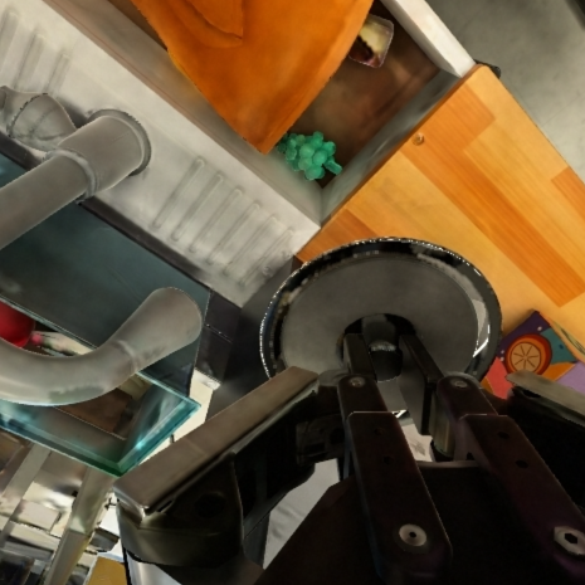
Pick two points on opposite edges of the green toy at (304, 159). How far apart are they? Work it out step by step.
Actual size: about 3.8 cm
Opposite edges: (294, 170), (323, 142)
Size in pixels = sqrt((323 - 294)^2 + (170 - 142)^2) = 40 px
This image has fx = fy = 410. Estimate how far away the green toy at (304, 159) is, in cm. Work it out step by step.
Depth = focal length * actual size / size in pixels = 410 * 3.8 / 40 = 39.0 cm
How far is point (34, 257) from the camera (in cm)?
23.1
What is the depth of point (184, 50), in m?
0.281
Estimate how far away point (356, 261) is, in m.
0.150
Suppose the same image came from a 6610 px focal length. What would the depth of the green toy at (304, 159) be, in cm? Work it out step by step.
Depth = focal length * actual size / size in pixels = 6610 * 3.8 / 40 = 628.0 cm
